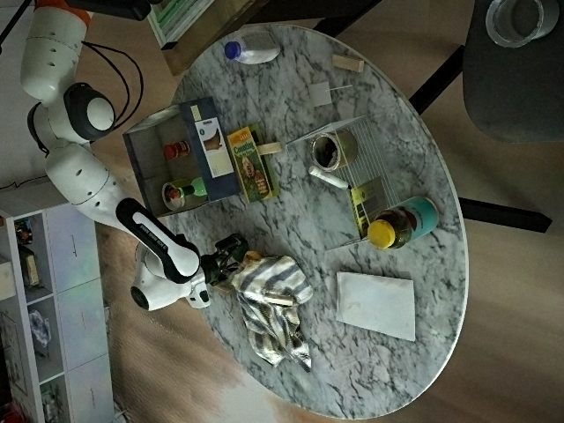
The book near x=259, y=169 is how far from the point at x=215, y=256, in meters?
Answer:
~0.26 m
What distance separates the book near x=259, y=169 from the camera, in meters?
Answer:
~1.63 m
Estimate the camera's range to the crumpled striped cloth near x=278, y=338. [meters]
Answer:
~1.73 m
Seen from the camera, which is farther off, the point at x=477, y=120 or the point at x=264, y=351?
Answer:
The point at x=264, y=351
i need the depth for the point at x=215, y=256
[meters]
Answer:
~1.69 m
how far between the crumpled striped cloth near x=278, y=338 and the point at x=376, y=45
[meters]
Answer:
~1.08 m
